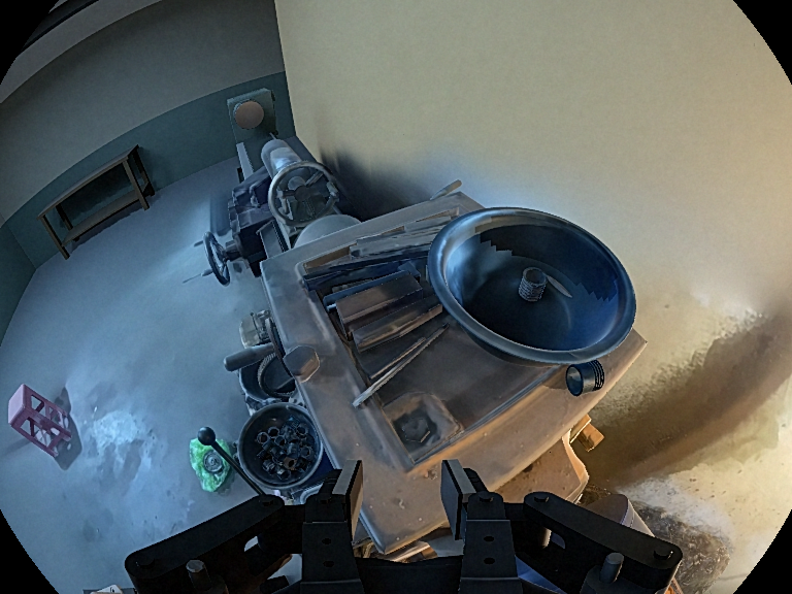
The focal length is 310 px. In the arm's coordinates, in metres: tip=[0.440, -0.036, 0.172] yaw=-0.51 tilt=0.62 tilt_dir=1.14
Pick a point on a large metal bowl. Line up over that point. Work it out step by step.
Large metal bowl: pixel (528, 331)
Where the gripper would land: (406, 500)
Offset right in the picture ≈ 0.123 m
Offset up in the picture ≈ 0.150 m
Picture right, in the arm's axes = (cos(yaw), sin(yaw)) = (cos(-0.51), sin(-0.51)) = (0.873, -0.488)
Picture up, in the arm's axes = (-sin(yaw), cos(yaw)) = (0.488, 0.873)
Move = offset right · picture right + offset up · picture up = 0.123 · (0.873, -0.488) + 0.150 · (0.488, 0.873) = (0.181, 0.071) m
Goal = tip + move = (0.440, -0.036) + (0.181, 0.071) = (0.621, 0.035) m
Length of the move = √(0.181² + 0.071²) = 0.194 m
Lined up to begin with (within 0.02 m)? 0.194 ≥ 0.02, so no
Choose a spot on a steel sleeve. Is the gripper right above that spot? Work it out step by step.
Steel sleeve: pixel (590, 383)
Where the gripper would land: (406, 500)
Offset right in the picture ≈ 0.153 m
Offset up in the picture ≈ 0.072 m
Picture right, in the arm's axes = (cos(yaw), sin(yaw)) = (cos(-0.51), sin(-0.51)) = (0.873, -0.488)
Picture up, in the arm's axes = (-sin(yaw), cos(yaw)) = (0.488, 0.873)
Move = offset right · picture right + offset up · picture up = 0.153 · (0.873, -0.488) + 0.072 · (0.488, 0.873) = (0.169, -0.012) m
Goal = tip + move = (0.440, -0.036) + (0.169, -0.012) = (0.609, -0.048) m
Length of the move = √(0.169² + (-0.012)²) = 0.169 m
Lined up (within 0.02 m)? 0.169 ≥ 0.02, so no
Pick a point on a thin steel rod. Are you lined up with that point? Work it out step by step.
Thin steel rod: pixel (417, 352)
Where the gripper would land: (406, 500)
Offset right in the picture ≈ 0.010 m
Offset up in the picture ≈ 0.129 m
Picture right, in the arm's axes = (cos(yaw), sin(yaw)) = (cos(-0.51), sin(-0.51)) = (0.873, -0.488)
Picture up, in the arm's axes = (-sin(yaw), cos(yaw)) = (0.488, 0.873)
Move = offset right · picture right + offset up · picture up = 0.010 · (0.873, -0.488) + 0.129 · (0.488, 0.873) = (0.072, 0.108) m
Goal = tip + move = (0.440, -0.036) + (0.072, 0.108) = (0.512, 0.072) m
Length of the move = √(0.072² + 0.108²) = 0.130 m
Lined up (within 0.02 m)? 0.130 ≥ 0.02, so no
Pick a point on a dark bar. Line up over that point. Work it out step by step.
Dark bar: pixel (395, 299)
Where the gripper would land: (406, 500)
Offset right in the picture ≈ -0.008 m
Offset up in the picture ≈ 0.174 m
Picture right, in the arm's axes = (cos(yaw), sin(yaw)) = (cos(-0.51), sin(-0.51)) = (0.873, -0.488)
Picture up, in the arm's axes = (-sin(yaw), cos(yaw)) = (0.488, 0.873)
Move = offset right · picture right + offset up · picture up = -0.008 · (0.873, -0.488) + 0.174 · (0.488, 0.873) = (0.078, 0.156) m
Goal = tip + move = (0.440, -0.036) + (0.078, 0.156) = (0.518, 0.120) m
Length of the move = √(0.078² + 0.156²) = 0.174 m
Lined up to begin with (within 0.02 m)? 0.174 ≥ 0.02, so no
